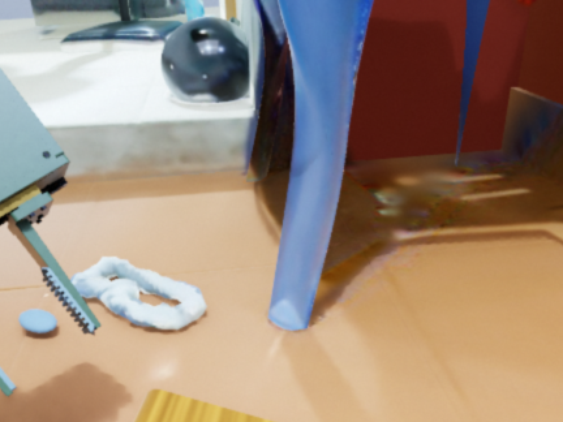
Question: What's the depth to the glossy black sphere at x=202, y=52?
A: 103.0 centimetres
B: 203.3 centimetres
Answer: A

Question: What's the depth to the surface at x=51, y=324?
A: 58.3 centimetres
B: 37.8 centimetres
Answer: A

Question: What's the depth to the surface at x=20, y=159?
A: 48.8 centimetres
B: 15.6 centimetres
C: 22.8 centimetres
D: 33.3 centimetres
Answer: D

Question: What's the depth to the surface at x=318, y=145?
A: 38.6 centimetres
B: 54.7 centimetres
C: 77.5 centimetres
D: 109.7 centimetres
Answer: B

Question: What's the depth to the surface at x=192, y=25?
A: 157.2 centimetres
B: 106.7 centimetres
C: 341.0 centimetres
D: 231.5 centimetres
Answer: B

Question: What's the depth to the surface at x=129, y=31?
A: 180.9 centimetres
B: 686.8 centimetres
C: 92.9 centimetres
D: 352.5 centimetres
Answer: A

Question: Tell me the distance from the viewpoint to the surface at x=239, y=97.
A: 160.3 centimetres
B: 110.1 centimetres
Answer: B

